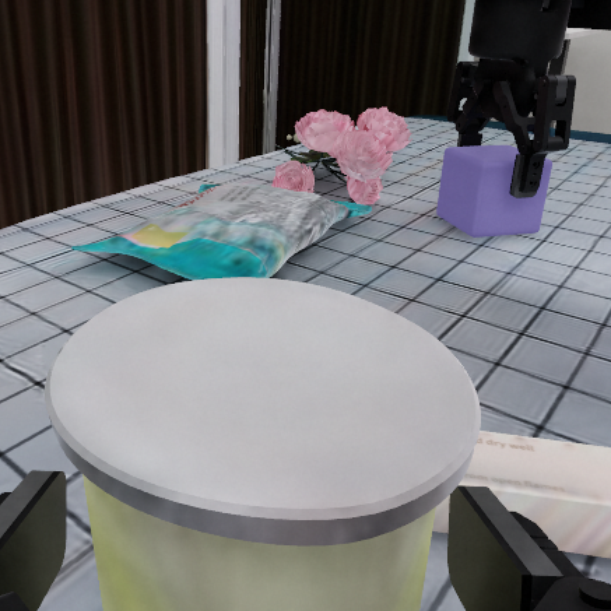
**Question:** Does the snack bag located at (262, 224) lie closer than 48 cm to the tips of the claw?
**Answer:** Yes

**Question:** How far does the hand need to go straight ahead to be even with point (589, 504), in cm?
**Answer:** ~9.4 cm

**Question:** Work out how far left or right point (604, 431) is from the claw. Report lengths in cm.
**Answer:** 17.5 cm right

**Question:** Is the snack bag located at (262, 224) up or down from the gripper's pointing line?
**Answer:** Up

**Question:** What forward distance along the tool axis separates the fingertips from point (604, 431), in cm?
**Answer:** ~17.7 cm

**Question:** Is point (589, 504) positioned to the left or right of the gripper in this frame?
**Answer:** Right

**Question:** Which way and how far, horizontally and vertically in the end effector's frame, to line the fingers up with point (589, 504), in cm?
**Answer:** 12.5 cm right, then 4.0 cm down

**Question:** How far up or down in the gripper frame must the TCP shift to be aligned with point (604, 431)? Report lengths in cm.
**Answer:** 4.1 cm down

